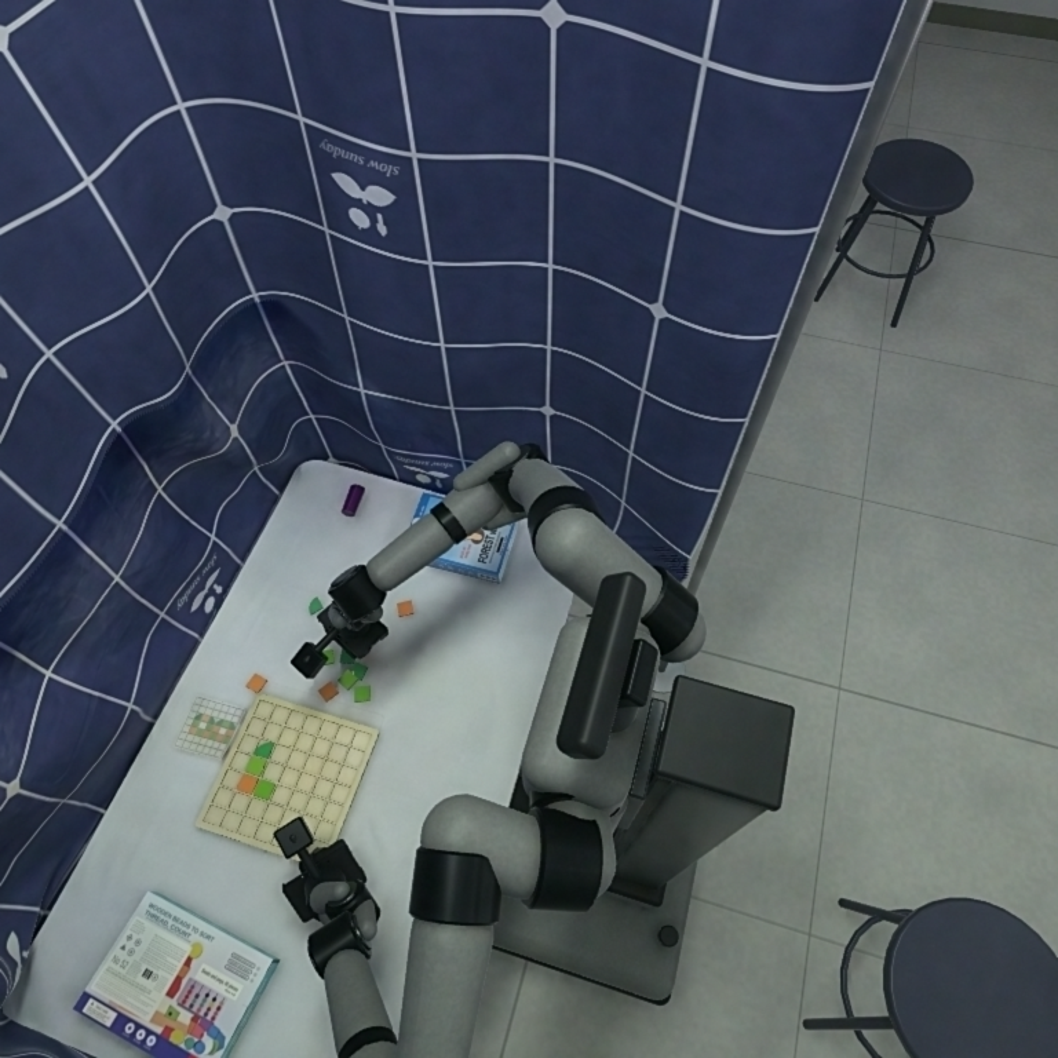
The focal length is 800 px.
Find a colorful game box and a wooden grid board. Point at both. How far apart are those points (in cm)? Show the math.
Colorful game box: at (161, 984), depth ≈ 112.2 cm
Wooden grid board: at (328, 755), depth ≈ 129.8 cm
Gap in the image plane ≈ 33.0 cm
Depth gap = 129.8 − 112.2 = 17.6 cm
Total distance = √(gap in the image plane² + depth gap²) = √(33.0² + 17.6²) = 37.4 cm
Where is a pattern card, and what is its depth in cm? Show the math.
Location: (211, 722)
Opposite edges: (198, 753), (221, 701)
Apparent size = √((221 − 198)² + (753 − 701)²) = 57 px
True size ≈ 8.9 cm
Distance from the camera = focal length × true size ÷ apparent size = 800 × 8.9 ÷ 57 = 124.9 cm
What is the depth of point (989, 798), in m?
1.96
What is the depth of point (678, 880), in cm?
170.3
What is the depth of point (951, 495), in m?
2.37
